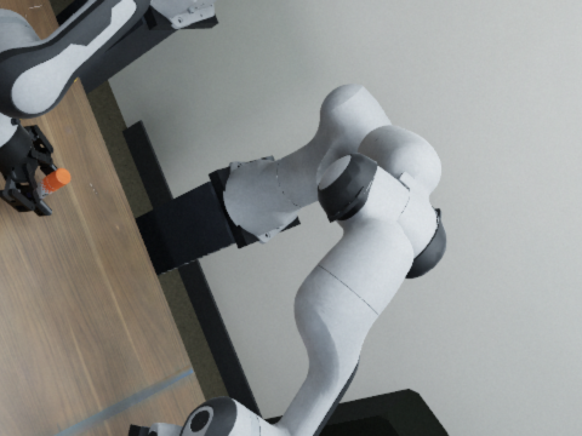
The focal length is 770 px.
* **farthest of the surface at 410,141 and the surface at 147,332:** the surface at 147,332
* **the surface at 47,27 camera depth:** 1.42 m
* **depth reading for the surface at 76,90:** 1.43 m
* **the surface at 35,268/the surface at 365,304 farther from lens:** the surface at 35,268
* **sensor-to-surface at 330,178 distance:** 1.11 m
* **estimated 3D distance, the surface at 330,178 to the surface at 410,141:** 0.16 m
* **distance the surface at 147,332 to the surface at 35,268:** 0.24 m
